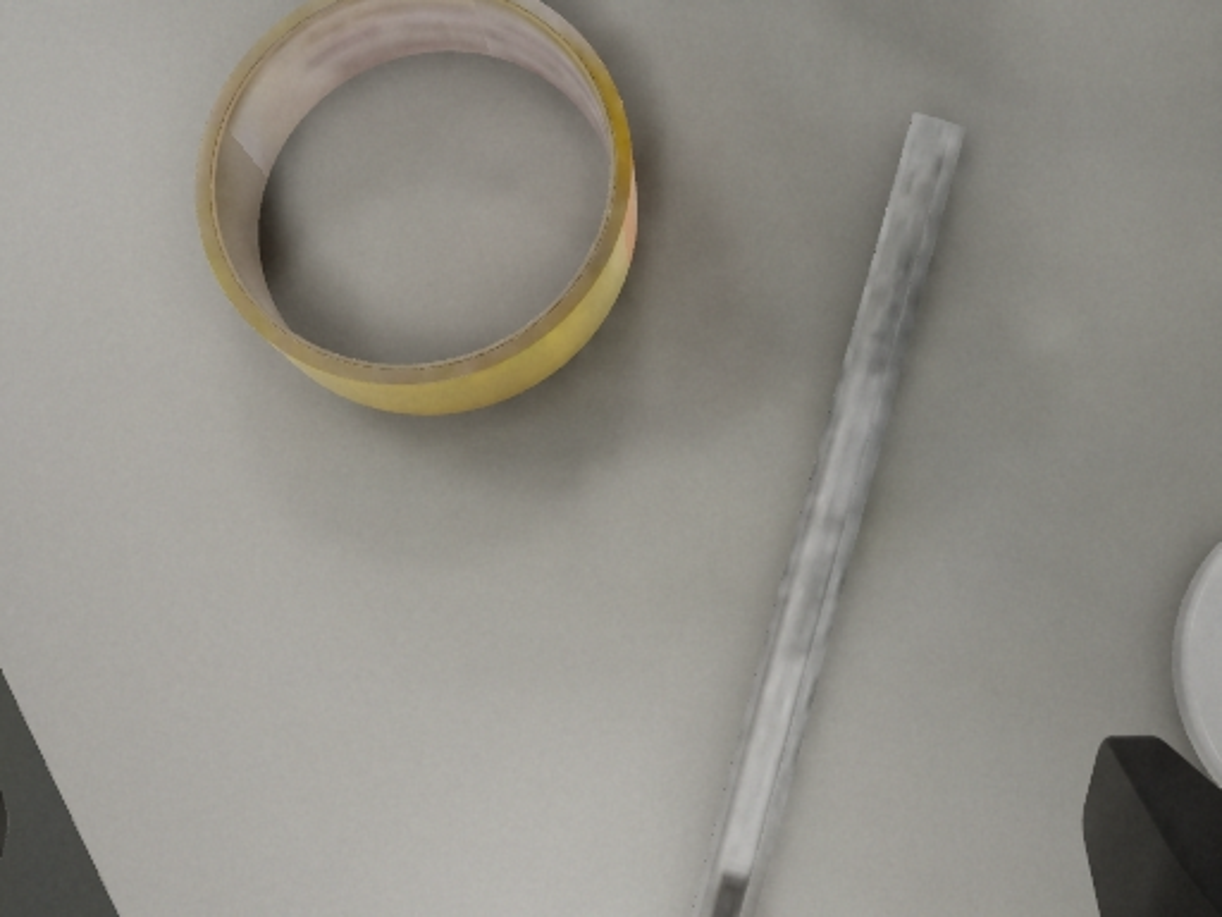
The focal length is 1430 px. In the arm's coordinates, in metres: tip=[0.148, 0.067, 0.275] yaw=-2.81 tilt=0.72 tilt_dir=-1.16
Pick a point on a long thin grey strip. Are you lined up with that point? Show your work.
Long thin grey strip: pixel (721, 870)
Where the gripper would land if it went straight down: (644, 724)
Offset right in the image ≈ 0.016 m
Offset up in the image ≈ -0.029 m
Image right, in the arm's axes = (cos(yaw), sin(yaw)) = (cos(-2.81), sin(-2.81)) = (-0.946, -0.326)
Image up, in the arm's axes = (-sin(yaw), cos(yaw)) = (0.326, -0.946)
Move = offset right · image right + offset up · image up = 0.016 · (-0.946, -0.326) + (-0.029) · (0.326, -0.946) = (-0.025, 0.022) m
Target = tip + move = (0.148, 0.067) + (-0.025, 0.022) = (0.123, 0.089) m
Length of the move = √((-0.025)² + 0.022²) = 0.033 m
Lined up (within 0.02 m)? 0.033 ≥ 0.02, so no
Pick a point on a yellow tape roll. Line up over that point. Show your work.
Yellow tape roll: pixel (504, 29)
Where the gripper would land if it went straight down: (644, 724)
Offset right in the image ≈ -0.028 m
Offset up in the image ≈ 0.145 m
Image right, in the arm's axes = (cos(yaw), sin(yaw)) = (cos(-2.81), sin(-2.81)) = (-0.946, -0.326)
Image up, in the arm's axes = (-sin(yaw), cos(yaw)) = (0.326, -0.946)
Move = offset right · image right + offset up · image up = -0.028 · (-0.946, -0.326) + 0.145 · (0.326, -0.946) = (0.074, -0.128) m
Target = tip + move = (0.148, 0.067) + (0.074, -0.128) = (0.222, -0.061) m
Length of the move = √(0.074² + (-0.128)²) = 0.148 m
Lined up before moving (within 0.02 m)? 0.148 ≥ 0.02, so no
